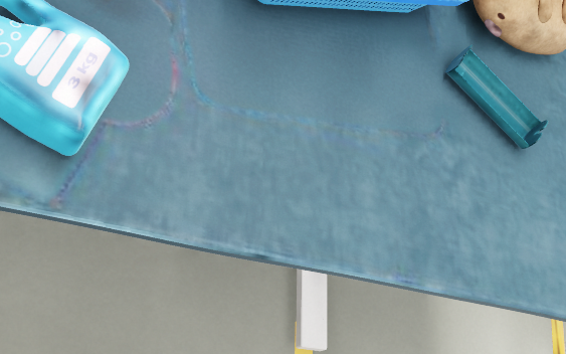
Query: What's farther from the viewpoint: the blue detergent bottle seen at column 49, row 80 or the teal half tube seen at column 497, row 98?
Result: The teal half tube.
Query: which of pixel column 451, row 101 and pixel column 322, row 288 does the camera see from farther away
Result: Pixel column 322, row 288.
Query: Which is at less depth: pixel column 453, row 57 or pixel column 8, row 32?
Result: Pixel column 8, row 32.
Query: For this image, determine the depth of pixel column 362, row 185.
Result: About 96.6cm.
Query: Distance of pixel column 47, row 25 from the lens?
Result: About 75.3cm.
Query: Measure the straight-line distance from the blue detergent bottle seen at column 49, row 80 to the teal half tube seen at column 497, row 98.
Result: About 70.8cm.
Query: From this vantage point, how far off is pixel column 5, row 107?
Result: About 72.5cm.
